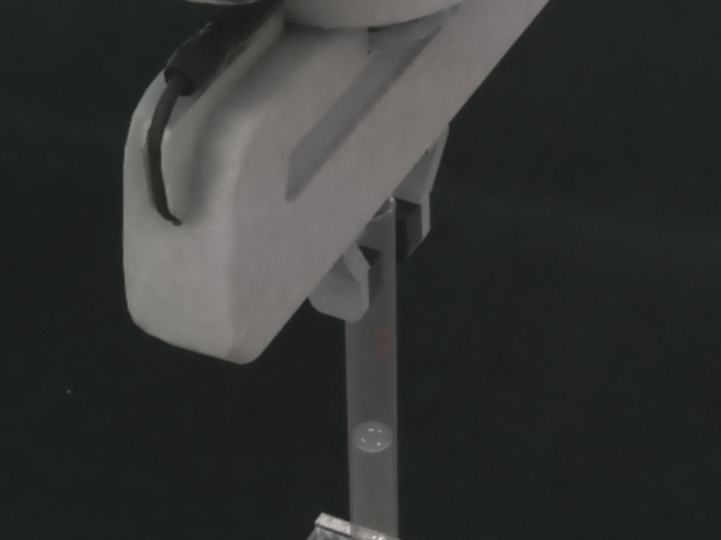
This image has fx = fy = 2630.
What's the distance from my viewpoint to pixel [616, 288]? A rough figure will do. roughly 44 inches
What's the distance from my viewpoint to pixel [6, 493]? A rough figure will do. roughly 41 inches
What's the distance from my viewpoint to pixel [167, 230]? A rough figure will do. roughly 26 inches
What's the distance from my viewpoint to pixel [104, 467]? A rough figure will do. roughly 41 inches
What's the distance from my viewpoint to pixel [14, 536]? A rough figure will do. roughly 40 inches
